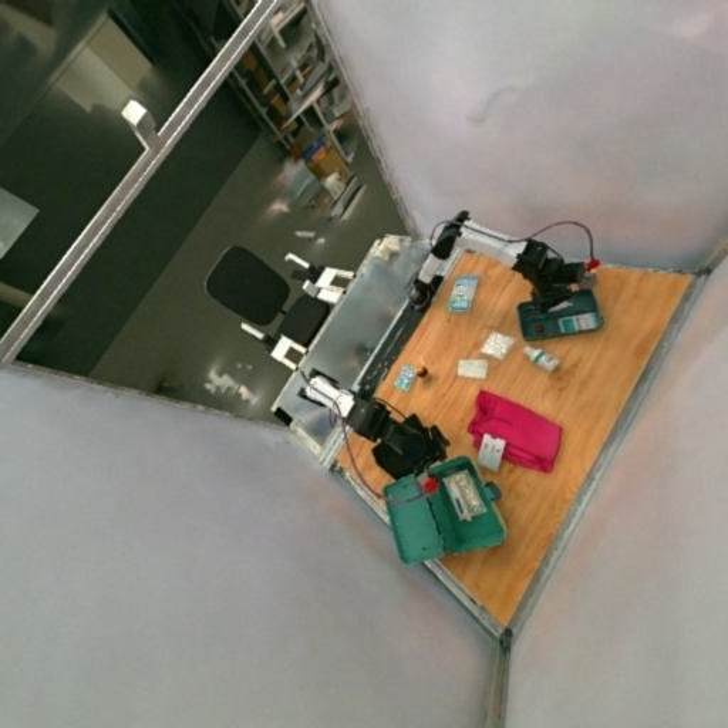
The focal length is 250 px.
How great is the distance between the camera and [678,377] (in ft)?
1.731

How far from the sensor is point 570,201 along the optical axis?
30.88 inches

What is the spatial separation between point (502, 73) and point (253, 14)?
24.77 inches

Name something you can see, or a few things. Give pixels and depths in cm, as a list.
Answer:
- green medicine kit box [428, 539]: 72.2 cm
- dark green tray [585, 299]: 83.3 cm
- pink folded cloth [525, 428]: 76.1 cm

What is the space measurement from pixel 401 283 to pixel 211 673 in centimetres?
131.6

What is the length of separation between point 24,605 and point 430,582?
85.0 centimetres

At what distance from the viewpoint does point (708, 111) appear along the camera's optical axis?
501mm

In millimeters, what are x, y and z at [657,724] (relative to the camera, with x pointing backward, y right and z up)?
(-191, 226, -277)

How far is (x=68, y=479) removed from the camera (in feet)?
1.372

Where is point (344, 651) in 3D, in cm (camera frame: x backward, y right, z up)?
(-42.4, -3.3, -49.1)

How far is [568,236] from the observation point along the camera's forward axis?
2.921 feet

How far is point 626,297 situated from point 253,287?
210.8 centimetres

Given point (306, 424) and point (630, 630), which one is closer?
point (630, 630)

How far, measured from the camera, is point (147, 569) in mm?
367

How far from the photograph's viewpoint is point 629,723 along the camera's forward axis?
0.703 ft

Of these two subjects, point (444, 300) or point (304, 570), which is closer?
point (304, 570)

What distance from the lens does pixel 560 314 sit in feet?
2.739

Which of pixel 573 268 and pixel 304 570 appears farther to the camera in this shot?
pixel 573 268
